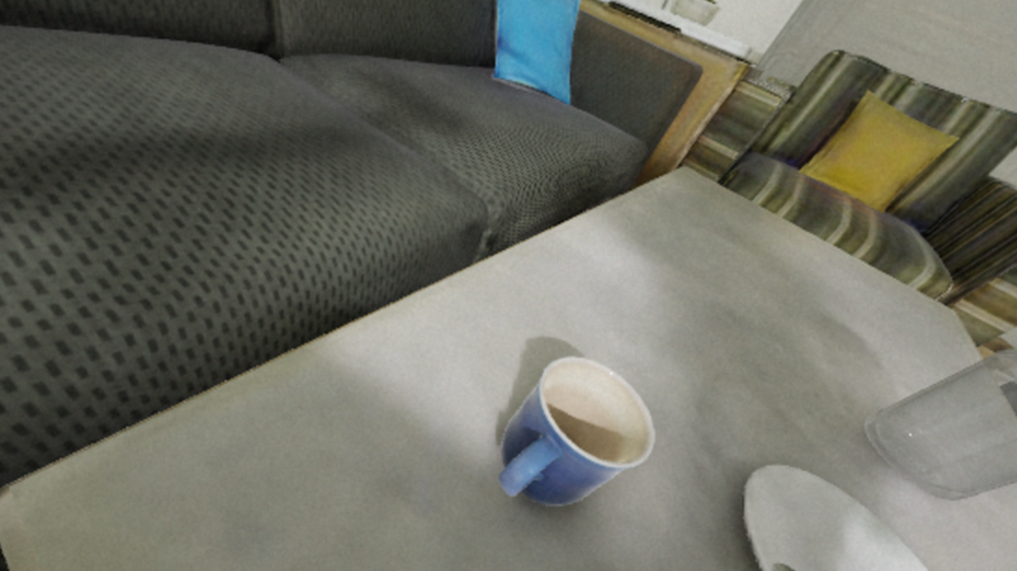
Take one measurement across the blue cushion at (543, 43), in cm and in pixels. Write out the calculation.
Physical size ≈ 20.4 cm
Opposite edges: (497, 38), (571, 47)
Size in the image = √((571 - 497)² + (47 - 38)²) = 75 px
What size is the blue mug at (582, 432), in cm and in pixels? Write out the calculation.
Physical size ≈ 8.3 cm
Opposite edges: (536, 502), (620, 376)
Size in the image = √((620 - 536)² + (502 - 376)²) = 151 px
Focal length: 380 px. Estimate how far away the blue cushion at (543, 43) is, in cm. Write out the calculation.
Distance from the camera = focal length · physical size / size in the image = 380 · 20.4 / 75 = 103.4 cm
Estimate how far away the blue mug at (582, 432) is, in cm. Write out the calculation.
Distance from the camera = focal length · physical size / size in the image = 380 · 8.3 / 151 = 20.9 cm
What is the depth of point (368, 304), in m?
0.422
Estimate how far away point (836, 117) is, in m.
1.259
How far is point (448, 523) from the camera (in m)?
0.196
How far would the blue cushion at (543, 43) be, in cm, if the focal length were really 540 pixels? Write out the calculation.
Distance from the camera = focal length · physical size / size in the image = 540 · 20.4 / 75 = 146.9 cm
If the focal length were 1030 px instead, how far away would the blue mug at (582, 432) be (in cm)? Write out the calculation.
Distance from the camera = focal length · physical size / size in the image = 1030 · 8.3 / 151 = 56.6 cm
